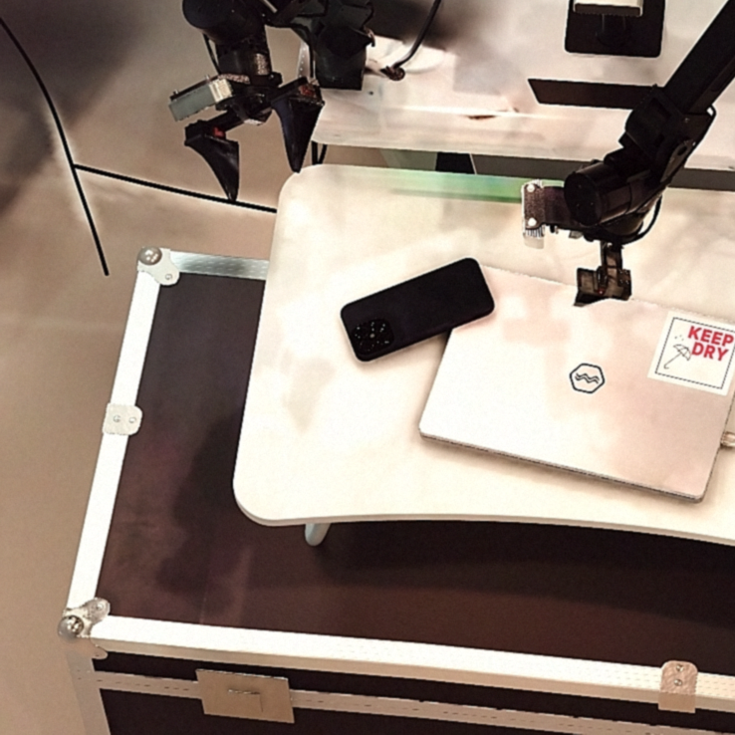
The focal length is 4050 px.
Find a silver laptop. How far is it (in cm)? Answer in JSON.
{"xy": [532, 393], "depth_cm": 443.1}
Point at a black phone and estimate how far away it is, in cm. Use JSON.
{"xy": [388, 319], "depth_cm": 449.0}
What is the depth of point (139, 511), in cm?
460.5
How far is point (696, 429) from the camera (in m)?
4.400
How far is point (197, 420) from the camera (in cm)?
466.6
